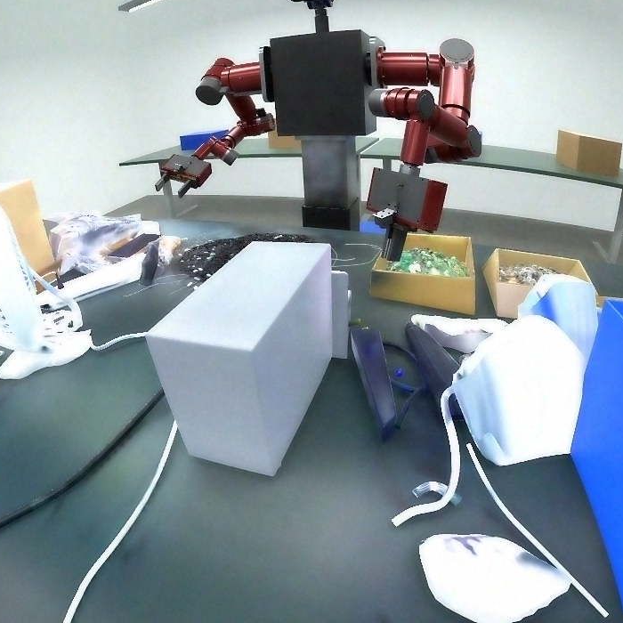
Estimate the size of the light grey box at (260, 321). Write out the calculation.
True size ~ 29.1 cm
Edge pixels: (185, 445), (309, 243)
Apparent size = sqrt((309 - 185)**2 + (445 - 243)**2) = 237 px
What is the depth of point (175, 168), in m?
1.132
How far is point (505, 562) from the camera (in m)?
0.232
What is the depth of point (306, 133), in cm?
108.9
